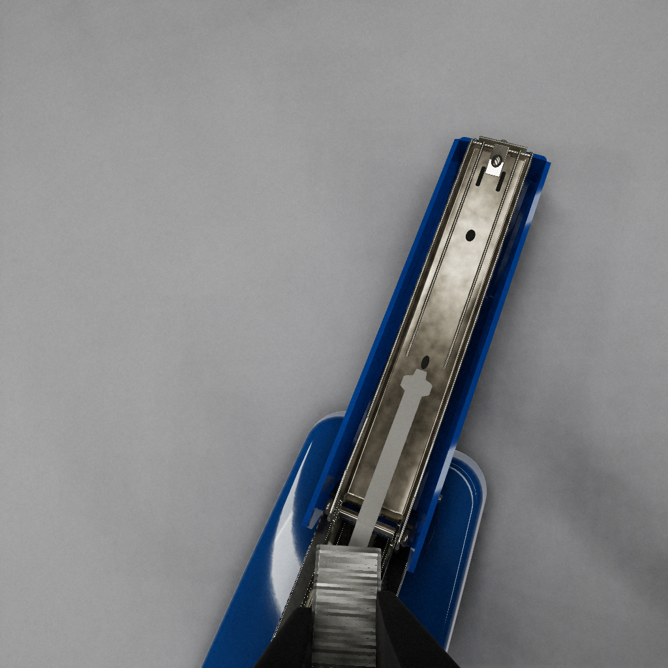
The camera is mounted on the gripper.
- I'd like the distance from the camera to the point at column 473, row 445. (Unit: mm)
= 160
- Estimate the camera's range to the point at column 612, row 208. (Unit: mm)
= 175
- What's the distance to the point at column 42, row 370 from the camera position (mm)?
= 184
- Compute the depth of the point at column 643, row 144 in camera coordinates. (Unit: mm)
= 180
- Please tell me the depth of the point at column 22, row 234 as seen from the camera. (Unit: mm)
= 200
